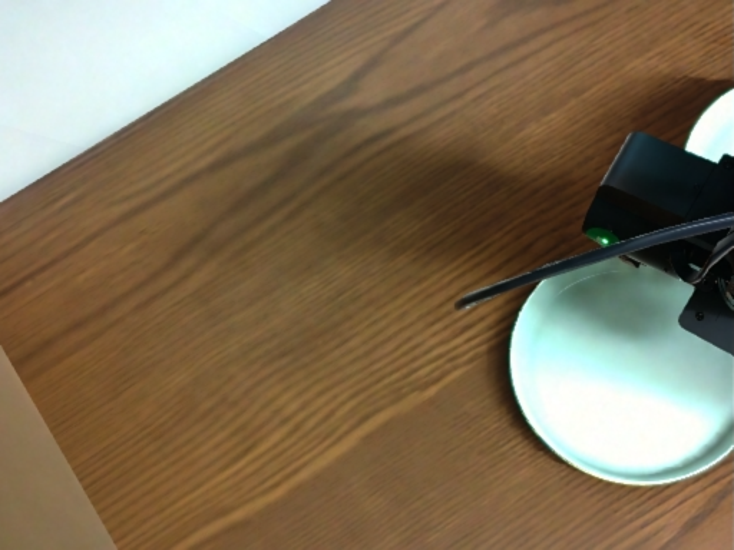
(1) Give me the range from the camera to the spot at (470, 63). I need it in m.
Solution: 0.938
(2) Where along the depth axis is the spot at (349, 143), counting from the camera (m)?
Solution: 0.920
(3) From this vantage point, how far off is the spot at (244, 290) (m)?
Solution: 0.881
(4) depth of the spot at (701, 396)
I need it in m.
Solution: 0.807
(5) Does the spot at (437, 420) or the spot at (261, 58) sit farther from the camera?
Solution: spot at (261, 58)
